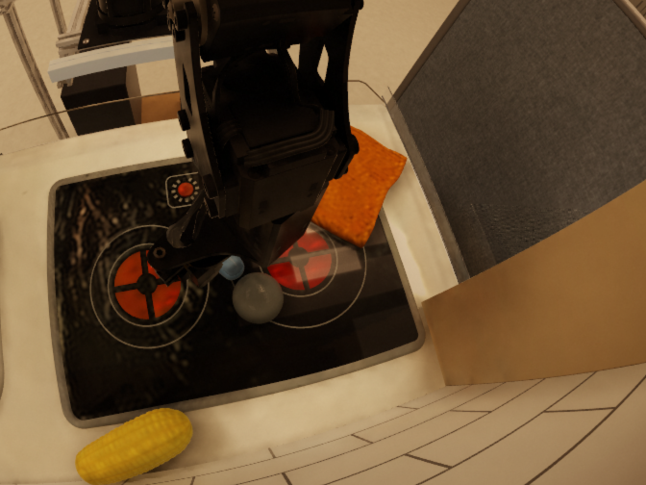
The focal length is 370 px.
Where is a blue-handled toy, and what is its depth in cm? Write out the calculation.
Pixel: (249, 296)
Endpoints: (232, 297), (283, 297)
Apparent size = 283 − 232 = 51 px
Real size ≈ 3.5 cm
Distance = focal length × real size / apparent size = 370 × 3.5 / 51 = 25.4 cm
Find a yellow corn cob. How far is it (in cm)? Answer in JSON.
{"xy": [164, 441], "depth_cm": 17.6}
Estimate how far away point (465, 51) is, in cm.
41.4
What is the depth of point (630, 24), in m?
0.215
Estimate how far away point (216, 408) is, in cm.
22.1
